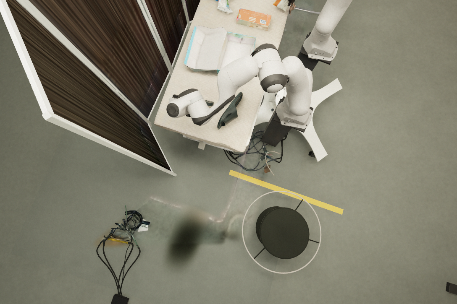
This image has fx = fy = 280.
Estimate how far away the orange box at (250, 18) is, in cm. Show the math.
Actual size ≈ 22.0 cm
Edge pixels: (237, 15), (269, 23)
Size in pixels = √((269 - 237)² + (23 - 15)²) = 33 px
Depth = focal length × actual size / size in pixels = 280 × 22.0 / 33 = 186.7 cm
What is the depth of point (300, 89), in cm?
129.6
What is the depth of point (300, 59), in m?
1.948
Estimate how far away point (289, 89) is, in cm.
131.8
